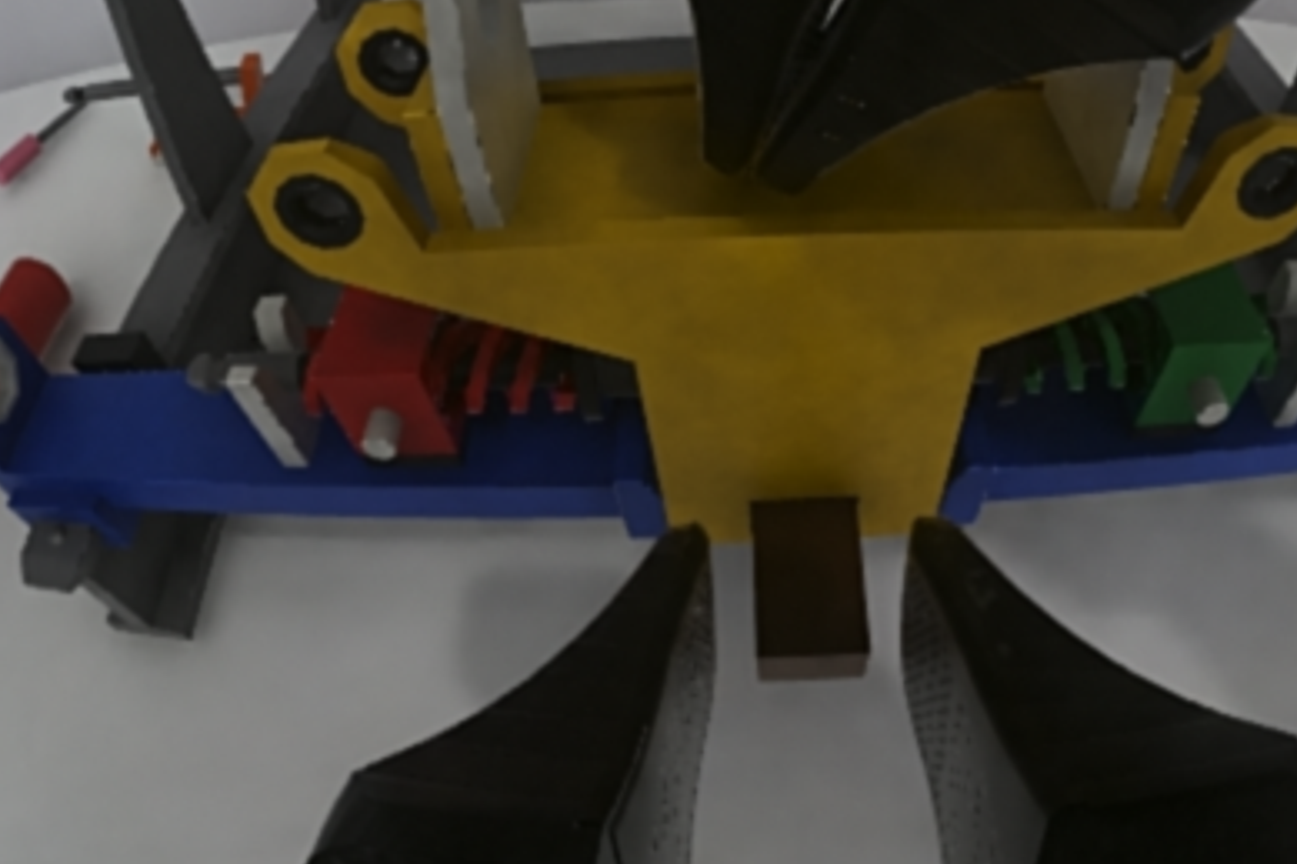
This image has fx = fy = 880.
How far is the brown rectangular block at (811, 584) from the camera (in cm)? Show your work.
Physical span ≈ 3.0 cm
Opposite edges: (811, 501), (811, 680)
Apparent span = 680 − 501 = 179 px
Depth = focal length × physical span / apparent span = 880 × 3.0 / 179 = 14.7 cm
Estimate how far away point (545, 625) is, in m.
0.194
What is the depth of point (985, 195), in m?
0.112
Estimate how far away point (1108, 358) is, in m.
0.142
